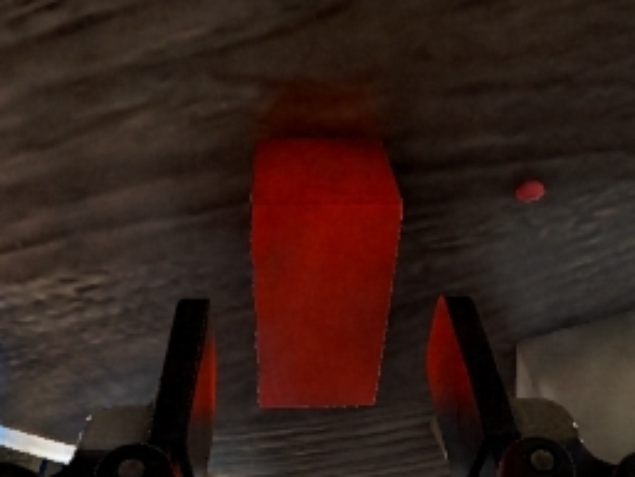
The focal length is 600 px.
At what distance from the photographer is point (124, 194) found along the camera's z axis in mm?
142

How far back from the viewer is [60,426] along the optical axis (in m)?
0.195

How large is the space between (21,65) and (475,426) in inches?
4.75

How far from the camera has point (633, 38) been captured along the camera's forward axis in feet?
0.407

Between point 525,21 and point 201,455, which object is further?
point 525,21

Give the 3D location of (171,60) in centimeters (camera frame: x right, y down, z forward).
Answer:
(-3.1, -3.9, 12.4)

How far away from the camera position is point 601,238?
0.158m

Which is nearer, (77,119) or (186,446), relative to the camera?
(186,446)

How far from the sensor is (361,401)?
0.478 feet

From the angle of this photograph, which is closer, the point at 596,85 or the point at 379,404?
the point at 596,85

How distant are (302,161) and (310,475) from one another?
13.9cm

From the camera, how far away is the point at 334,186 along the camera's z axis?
0.118 m

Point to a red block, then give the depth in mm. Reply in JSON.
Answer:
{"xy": [342, 223], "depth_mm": 115}

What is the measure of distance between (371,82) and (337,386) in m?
0.072

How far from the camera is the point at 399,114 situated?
0.134 metres

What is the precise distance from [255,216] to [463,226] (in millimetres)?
64

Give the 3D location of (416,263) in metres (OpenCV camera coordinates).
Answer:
(0.026, 0.007, 0.159)

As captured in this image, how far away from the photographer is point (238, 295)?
162mm
